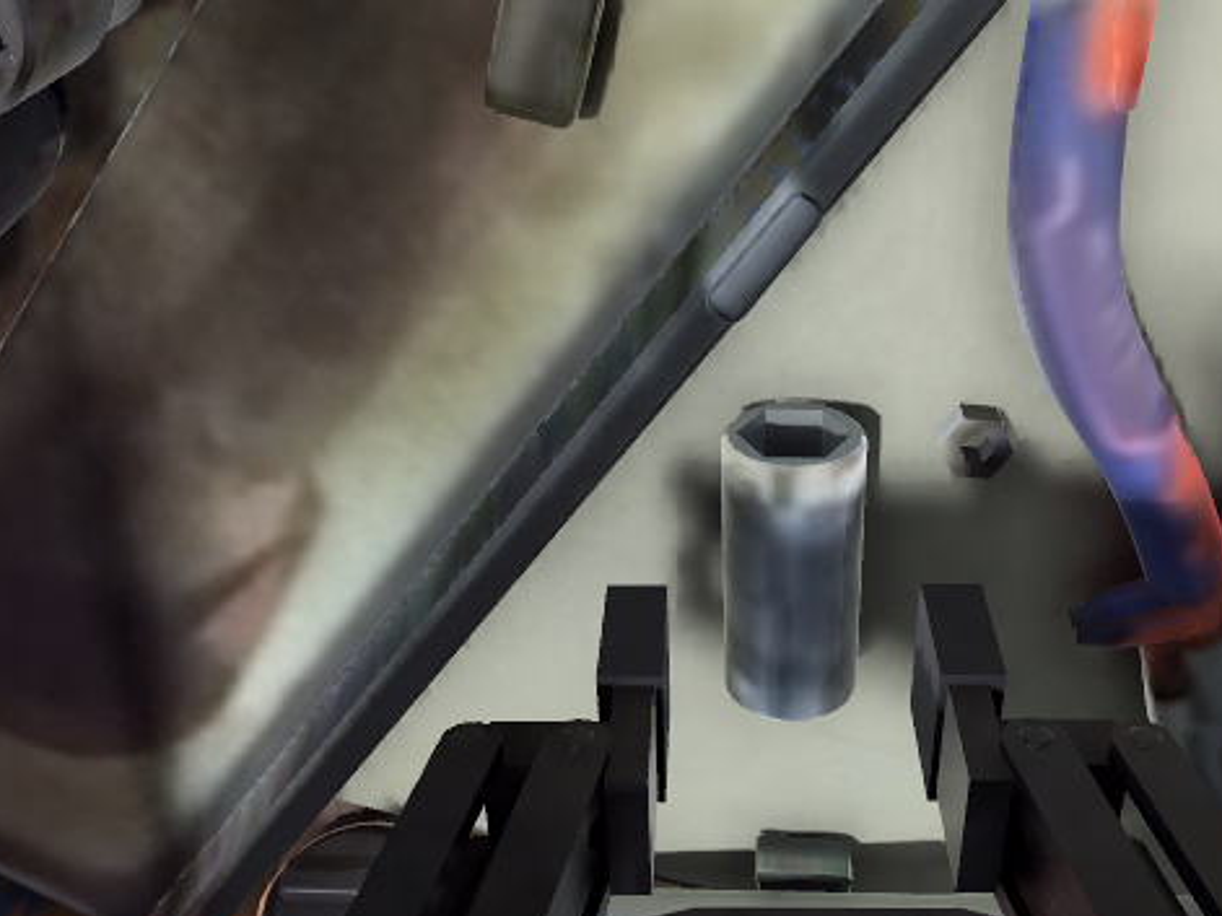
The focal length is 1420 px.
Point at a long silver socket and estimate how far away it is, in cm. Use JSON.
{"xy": [797, 662], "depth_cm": 21.0}
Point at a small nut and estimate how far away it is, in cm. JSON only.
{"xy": [1000, 442], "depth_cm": 20.9}
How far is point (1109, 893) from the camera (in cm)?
12.1
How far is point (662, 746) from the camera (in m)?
0.152
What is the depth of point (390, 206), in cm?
17.6
